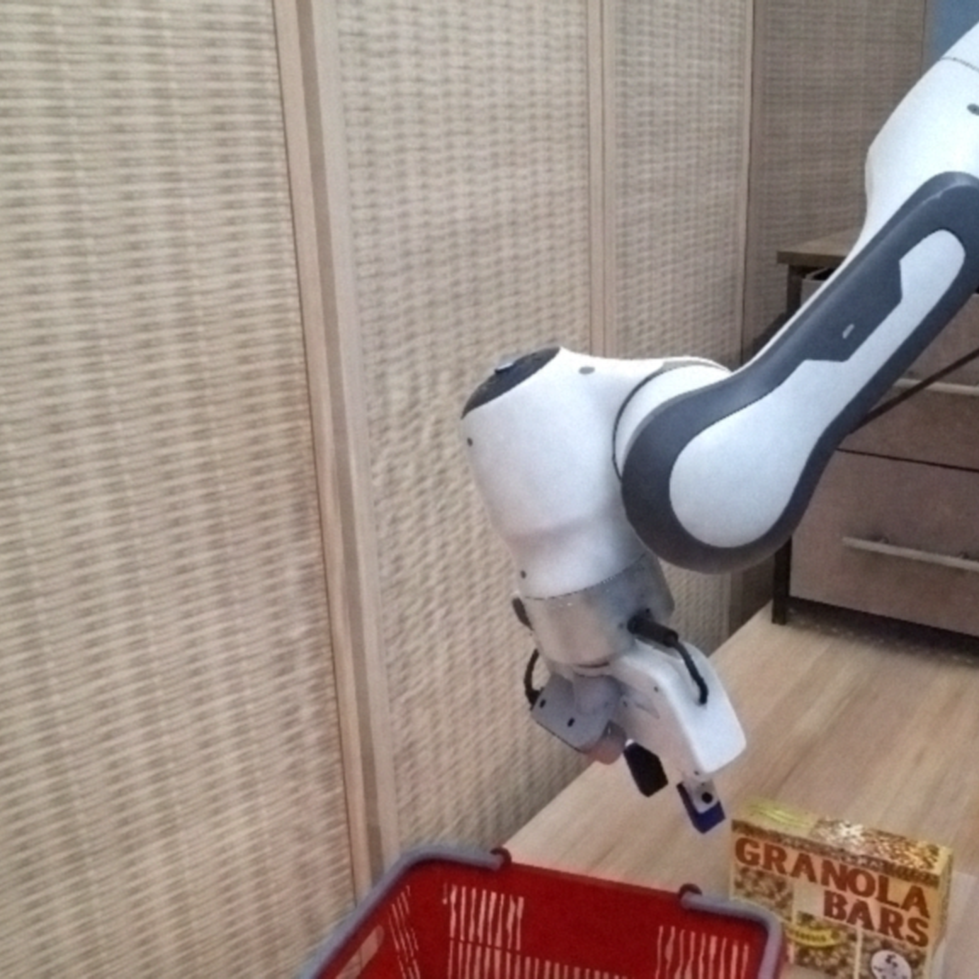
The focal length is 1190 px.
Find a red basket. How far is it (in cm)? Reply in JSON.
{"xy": [570, 911], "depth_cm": 82.3}
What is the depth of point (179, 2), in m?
0.71
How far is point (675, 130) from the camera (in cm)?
131.1
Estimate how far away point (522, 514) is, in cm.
69.0
